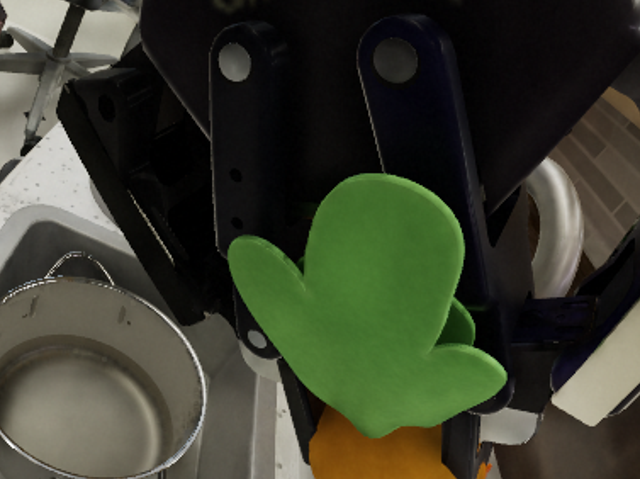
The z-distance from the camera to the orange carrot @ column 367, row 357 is 87 millimetres.
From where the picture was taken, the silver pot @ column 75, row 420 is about 297 millimetres away.
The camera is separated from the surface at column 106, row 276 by 326 millimetres.
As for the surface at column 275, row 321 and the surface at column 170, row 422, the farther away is the surface at column 170, row 422.
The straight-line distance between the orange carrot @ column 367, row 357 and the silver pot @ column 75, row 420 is 275 millimetres.
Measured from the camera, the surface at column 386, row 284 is 73 millimetres away.
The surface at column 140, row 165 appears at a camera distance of 111 millimetres.
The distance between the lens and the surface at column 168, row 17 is 88 millimetres.
